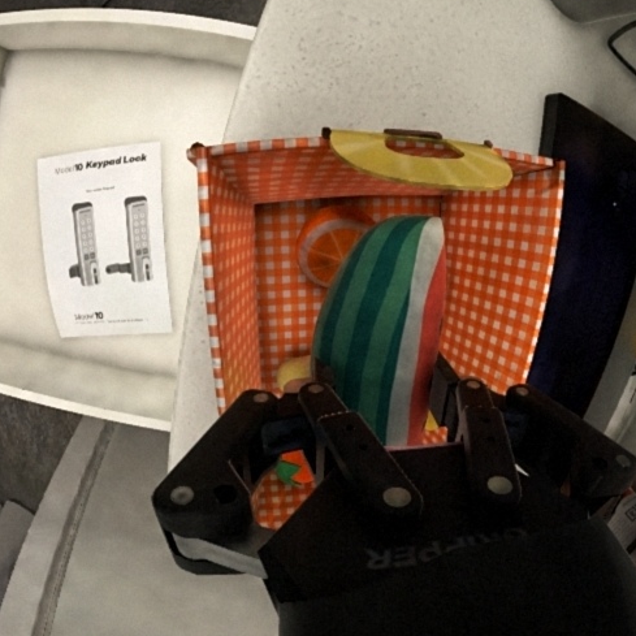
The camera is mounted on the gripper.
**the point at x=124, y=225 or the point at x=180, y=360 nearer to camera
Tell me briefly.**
The point at x=180, y=360 is nearer.

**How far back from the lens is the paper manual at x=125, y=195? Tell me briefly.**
35.7cm or so.

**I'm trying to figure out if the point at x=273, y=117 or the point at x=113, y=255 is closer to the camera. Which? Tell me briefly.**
the point at x=273, y=117

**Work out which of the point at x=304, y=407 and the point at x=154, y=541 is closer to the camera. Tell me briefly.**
It's the point at x=304, y=407.

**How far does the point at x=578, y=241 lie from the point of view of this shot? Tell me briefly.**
About 27.5cm.

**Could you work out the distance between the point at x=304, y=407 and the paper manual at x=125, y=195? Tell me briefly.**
I'd say 35.1cm.

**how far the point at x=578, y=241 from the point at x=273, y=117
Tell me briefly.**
About 26.8cm.

